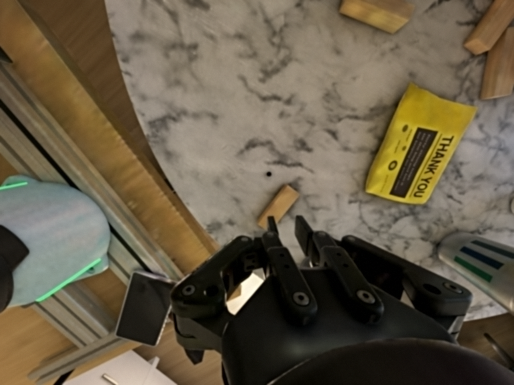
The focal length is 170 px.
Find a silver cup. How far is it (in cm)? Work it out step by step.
Position in the image: (487, 260)
Endpoints: (473, 284), (503, 243)
Apparent span = √((503 - 473)² + (284 - 243)²) = 51 px
True span ≈ 7.1 cm
Distance from the camera = focal length × true span / apparent span = 170 × 7.1 / 51 = 23.7 cm
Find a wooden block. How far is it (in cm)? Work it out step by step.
Position in the image: (289, 194)
Endpoints: (262, 227), (293, 188)
Apparent span = √((293 - 262)² + (227 - 188)²) = 50 px
True span ≈ 7.7 cm
Distance from the camera = focal length × true span / apparent span = 170 × 7.7 / 50 = 26.2 cm
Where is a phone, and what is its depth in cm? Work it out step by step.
Position in the image: (145, 302)
Endpoints: (123, 301), (168, 314)
Apparent span = √((168 - 123)² + (314 - 301)²) = 47 px
True span ≈ 8.1 cm
Distance from the camera = focal length × true span / apparent span = 170 × 8.1 / 47 = 29.3 cm
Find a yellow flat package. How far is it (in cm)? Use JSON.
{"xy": [415, 131], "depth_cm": 22.7}
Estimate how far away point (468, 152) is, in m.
0.254
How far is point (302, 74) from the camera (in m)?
0.225
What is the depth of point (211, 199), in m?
0.267
